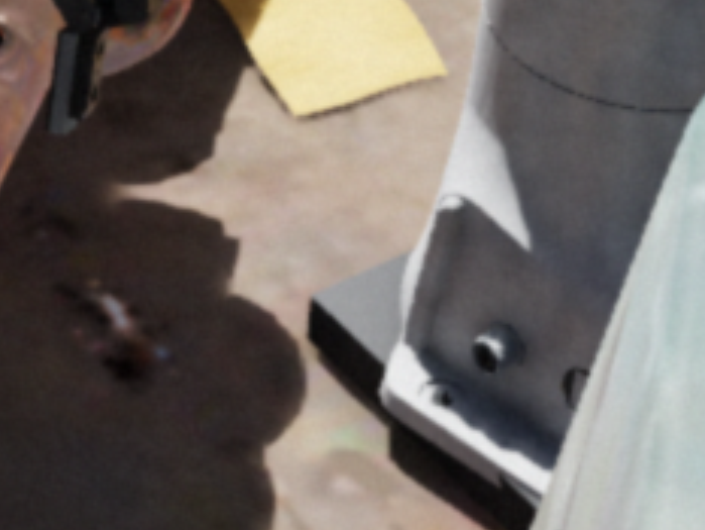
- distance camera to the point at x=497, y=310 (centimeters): 95.0
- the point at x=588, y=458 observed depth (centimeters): 68.3
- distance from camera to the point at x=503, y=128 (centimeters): 92.6
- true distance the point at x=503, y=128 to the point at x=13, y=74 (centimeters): 20.0
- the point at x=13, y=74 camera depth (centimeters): 101.3
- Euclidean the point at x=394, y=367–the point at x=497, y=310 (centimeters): 5.1
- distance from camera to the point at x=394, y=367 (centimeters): 98.1
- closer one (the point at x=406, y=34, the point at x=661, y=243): point at x=661, y=243
